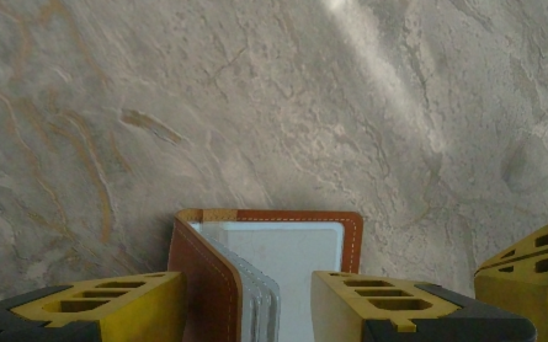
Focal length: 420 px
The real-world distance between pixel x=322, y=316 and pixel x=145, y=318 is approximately 1.7 inches.
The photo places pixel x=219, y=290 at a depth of 4.5 inches.
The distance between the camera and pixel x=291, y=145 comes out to 7.1 inches.
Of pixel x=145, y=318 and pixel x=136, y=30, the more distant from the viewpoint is pixel x=136, y=30.
